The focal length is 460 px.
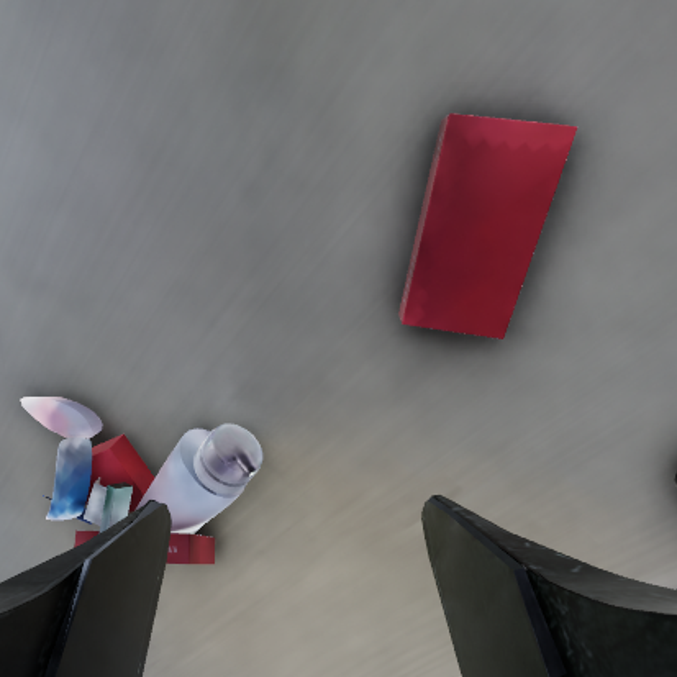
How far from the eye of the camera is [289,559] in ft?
0.839

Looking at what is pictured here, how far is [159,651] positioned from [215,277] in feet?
0.955

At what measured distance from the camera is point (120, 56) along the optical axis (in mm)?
190

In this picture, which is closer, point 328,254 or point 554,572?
point 554,572

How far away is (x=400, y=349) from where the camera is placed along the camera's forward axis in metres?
0.215

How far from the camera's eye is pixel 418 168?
0.196m

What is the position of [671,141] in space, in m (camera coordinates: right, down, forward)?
(0.107, -0.058, 0.191)

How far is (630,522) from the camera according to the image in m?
0.234

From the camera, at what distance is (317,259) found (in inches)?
8.13

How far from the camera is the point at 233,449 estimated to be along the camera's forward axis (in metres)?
0.205

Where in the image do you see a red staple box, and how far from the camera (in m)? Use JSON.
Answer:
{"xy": [497, 205], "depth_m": 0.182}

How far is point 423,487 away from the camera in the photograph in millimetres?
235

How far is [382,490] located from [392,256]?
0.117m

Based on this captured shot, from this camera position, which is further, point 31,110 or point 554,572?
point 31,110

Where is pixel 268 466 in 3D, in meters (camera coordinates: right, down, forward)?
(-0.040, 0.073, 0.237)

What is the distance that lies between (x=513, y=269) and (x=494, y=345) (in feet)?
0.125

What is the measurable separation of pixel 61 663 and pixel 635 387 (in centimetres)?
23.2

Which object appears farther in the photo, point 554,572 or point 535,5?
point 535,5
